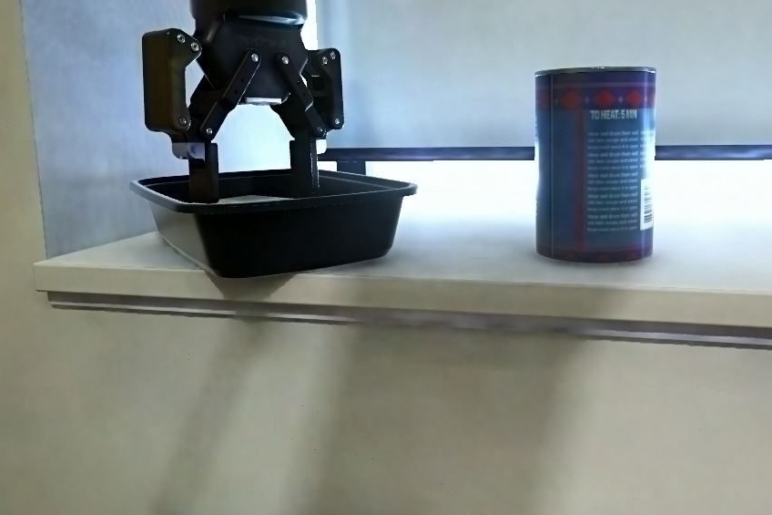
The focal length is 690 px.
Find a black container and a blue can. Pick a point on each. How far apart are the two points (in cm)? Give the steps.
Black container: pixel (297, 232), depth ≈ 39.0 cm
Blue can: pixel (595, 206), depth ≈ 40.3 cm
Gap in the image plane ≈ 17.1 cm
Depth gap = 40.3 - 39.0 = 1.3 cm
Total distance = √(gap in the image plane² + depth gap²) = √(17.1² + 1.3²) = 17.1 cm
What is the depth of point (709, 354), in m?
0.364
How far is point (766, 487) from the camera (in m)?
0.367
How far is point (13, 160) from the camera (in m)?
0.456
